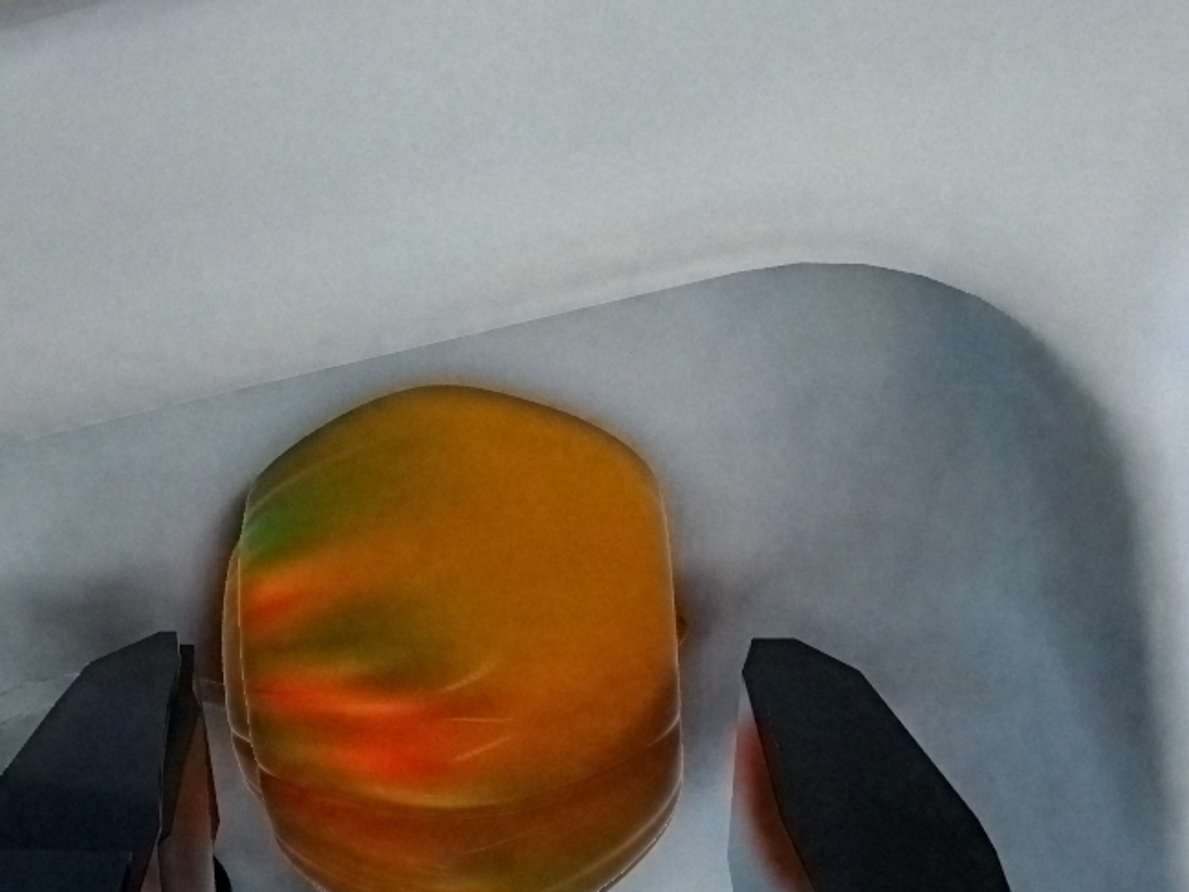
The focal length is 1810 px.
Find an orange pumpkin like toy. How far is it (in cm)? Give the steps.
Position in the image: (468, 744)
Endpoints: (223, 658), (679, 674)
Apparent size = sqrt((679 - 223)^2 + (674 - 658)^2) = 456 px
Actual size: about 4.6 cm
Depth = focal length * actual size / apparent size = 1810 * 4.6 / 456 = 18.3 cm
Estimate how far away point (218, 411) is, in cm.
18.7
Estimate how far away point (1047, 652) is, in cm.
16.5
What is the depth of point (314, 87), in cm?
11.2
